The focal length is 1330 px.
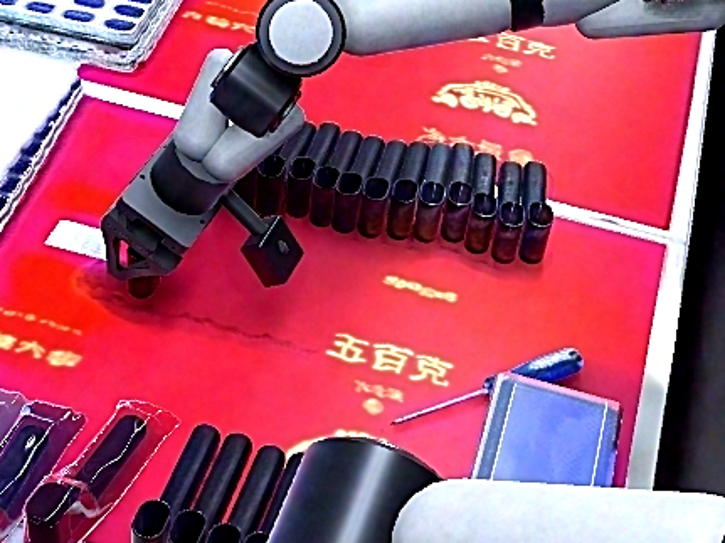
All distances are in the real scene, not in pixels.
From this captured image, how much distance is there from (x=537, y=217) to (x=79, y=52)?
1.648 ft

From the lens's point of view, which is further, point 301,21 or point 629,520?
point 301,21

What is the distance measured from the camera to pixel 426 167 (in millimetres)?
1272

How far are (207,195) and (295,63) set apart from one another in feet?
0.447

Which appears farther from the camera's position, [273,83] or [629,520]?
[273,83]

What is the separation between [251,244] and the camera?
1028 millimetres

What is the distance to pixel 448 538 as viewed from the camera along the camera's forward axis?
0.467 metres

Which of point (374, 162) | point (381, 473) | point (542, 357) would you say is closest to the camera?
point (381, 473)

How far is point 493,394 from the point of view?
1018mm

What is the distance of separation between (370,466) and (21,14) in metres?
0.960

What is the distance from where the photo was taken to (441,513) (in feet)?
1.555

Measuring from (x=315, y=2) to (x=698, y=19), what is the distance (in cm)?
26.6

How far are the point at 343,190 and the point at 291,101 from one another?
9.71 inches

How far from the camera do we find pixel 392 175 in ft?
4.107

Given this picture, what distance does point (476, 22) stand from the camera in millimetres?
940

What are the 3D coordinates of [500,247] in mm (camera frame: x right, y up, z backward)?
(123, 21, -1190)

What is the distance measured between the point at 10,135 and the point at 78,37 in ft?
0.543

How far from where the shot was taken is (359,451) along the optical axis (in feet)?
1.650

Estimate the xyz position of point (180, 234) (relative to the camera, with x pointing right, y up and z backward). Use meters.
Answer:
(-0.138, 0.028, -1.011)

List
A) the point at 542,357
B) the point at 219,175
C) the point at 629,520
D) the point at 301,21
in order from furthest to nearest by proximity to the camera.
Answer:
the point at 542,357 > the point at 219,175 > the point at 301,21 > the point at 629,520

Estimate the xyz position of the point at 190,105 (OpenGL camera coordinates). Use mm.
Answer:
(-127, 123, -981)

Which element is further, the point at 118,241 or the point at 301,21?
the point at 118,241

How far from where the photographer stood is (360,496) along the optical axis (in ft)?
1.615
